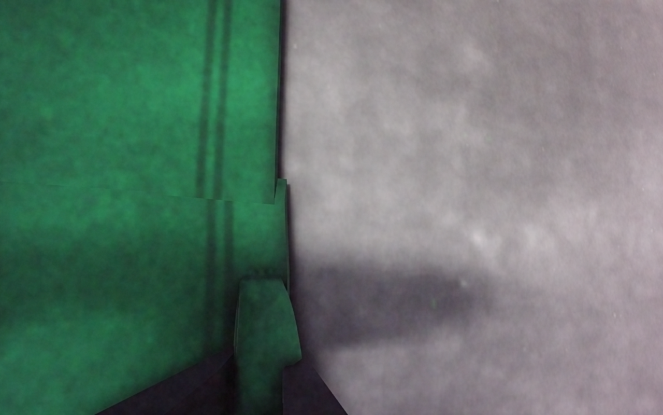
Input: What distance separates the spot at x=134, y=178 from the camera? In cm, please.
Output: 8.0
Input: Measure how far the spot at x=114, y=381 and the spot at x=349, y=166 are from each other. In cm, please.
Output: 7.6
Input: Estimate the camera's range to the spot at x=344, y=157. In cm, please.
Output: 10.6
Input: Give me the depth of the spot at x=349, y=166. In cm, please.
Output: 10.6
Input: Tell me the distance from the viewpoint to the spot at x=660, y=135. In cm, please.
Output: 16.9
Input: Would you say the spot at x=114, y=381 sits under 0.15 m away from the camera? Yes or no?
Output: yes
